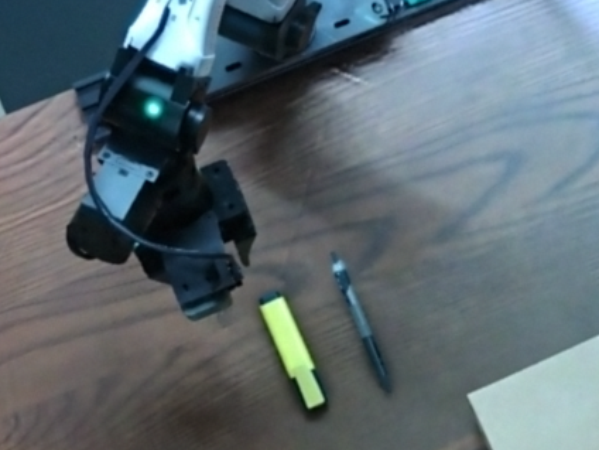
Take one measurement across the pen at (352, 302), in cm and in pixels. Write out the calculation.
True span ≈ 14.6 cm
Endpoints: (331, 251), (391, 393)
Span in pixels = √((391 - 331)² + (393 - 251)²) = 154 px
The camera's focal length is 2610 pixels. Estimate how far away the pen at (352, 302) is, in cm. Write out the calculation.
Depth = focal length × true span / span in pixels = 2610 × 14.6 / 154 = 247.4 cm
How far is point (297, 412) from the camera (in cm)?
245.2
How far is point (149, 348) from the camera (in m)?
2.46
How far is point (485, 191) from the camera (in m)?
2.48
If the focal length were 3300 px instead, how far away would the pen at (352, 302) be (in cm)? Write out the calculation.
Depth = focal length × true span / span in pixels = 3300 × 14.6 / 154 = 312.9 cm
